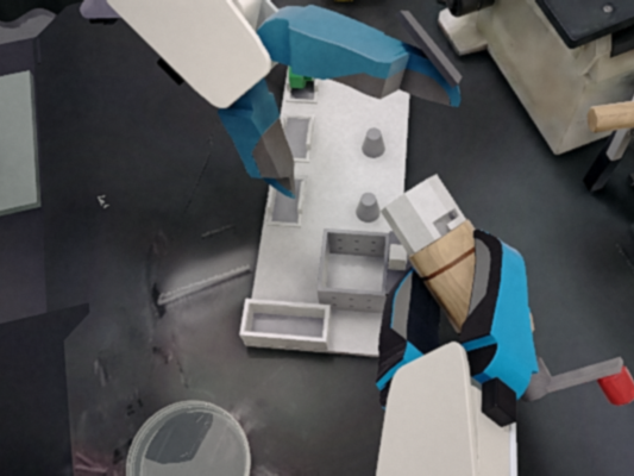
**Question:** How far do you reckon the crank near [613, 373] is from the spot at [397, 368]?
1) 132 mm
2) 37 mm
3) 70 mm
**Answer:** 1) 132 mm

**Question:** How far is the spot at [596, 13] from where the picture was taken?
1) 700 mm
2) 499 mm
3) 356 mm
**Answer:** 2) 499 mm

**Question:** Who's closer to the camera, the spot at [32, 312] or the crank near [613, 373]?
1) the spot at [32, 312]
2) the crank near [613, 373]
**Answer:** 2) the crank near [613, 373]

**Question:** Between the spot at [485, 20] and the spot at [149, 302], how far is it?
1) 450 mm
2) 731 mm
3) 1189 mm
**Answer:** 1) 450 mm

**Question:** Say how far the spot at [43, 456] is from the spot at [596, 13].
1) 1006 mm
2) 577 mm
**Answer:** 2) 577 mm

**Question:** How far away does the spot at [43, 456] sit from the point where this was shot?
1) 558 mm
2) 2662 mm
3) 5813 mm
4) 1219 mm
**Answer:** 1) 558 mm

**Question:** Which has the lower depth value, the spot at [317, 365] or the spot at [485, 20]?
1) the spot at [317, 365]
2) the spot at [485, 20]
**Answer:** 1) the spot at [317, 365]

